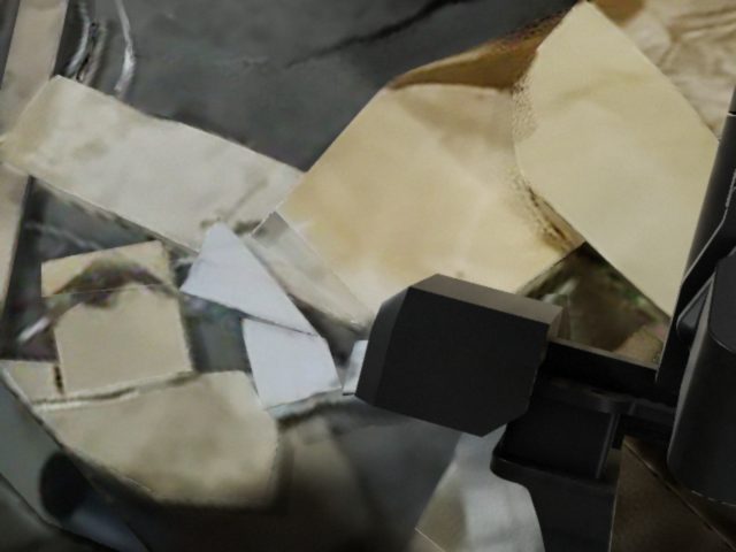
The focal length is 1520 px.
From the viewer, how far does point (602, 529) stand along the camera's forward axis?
1.130ft

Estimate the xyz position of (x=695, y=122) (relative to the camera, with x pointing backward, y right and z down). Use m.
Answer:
(-0.475, 0.102, -0.048)

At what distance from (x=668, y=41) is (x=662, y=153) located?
5.3cm

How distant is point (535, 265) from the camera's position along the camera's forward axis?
0.465 metres

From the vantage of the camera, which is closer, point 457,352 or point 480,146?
point 457,352

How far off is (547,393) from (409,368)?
3.1 cm

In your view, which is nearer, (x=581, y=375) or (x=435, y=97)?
(x=581, y=375)

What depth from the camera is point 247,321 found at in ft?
1.494

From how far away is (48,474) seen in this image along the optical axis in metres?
0.437

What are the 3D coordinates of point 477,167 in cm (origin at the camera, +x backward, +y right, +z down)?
(-48.1, 3.5, -3.4)

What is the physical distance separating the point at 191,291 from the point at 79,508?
0.073 meters

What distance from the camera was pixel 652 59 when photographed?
19.53 inches

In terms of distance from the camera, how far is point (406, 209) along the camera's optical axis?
0.475 m

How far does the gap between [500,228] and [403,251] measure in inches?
1.23

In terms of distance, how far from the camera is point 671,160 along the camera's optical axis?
18.23 inches

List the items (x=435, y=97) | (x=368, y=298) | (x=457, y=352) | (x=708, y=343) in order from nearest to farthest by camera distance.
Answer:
(x=708, y=343), (x=457, y=352), (x=368, y=298), (x=435, y=97)

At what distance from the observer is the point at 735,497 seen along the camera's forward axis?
28.4 centimetres
